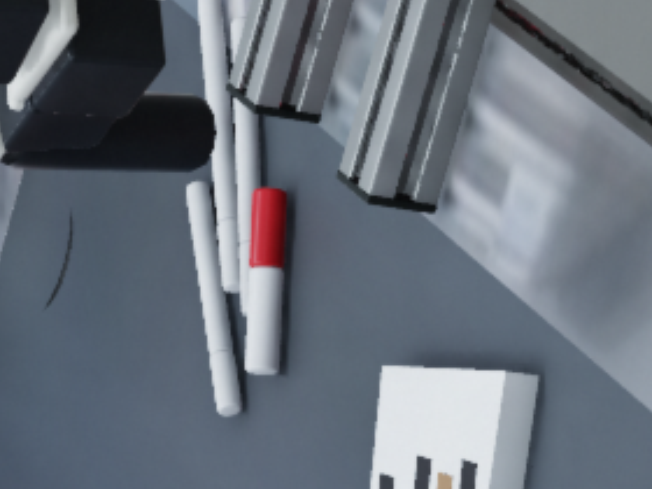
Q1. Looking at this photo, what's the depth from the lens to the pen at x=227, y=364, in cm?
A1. Roughly 219 cm.

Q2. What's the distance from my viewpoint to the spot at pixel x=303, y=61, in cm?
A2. Roughly 216 cm.

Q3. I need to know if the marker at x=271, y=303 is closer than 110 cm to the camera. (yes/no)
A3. No.

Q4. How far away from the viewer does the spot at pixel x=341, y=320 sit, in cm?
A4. Roughly 213 cm.

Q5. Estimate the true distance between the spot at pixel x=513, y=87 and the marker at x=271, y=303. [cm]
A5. Roughly 18 cm.

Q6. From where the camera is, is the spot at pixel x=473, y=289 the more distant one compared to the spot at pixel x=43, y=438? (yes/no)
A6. No.

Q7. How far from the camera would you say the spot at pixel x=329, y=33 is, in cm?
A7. Roughly 215 cm.

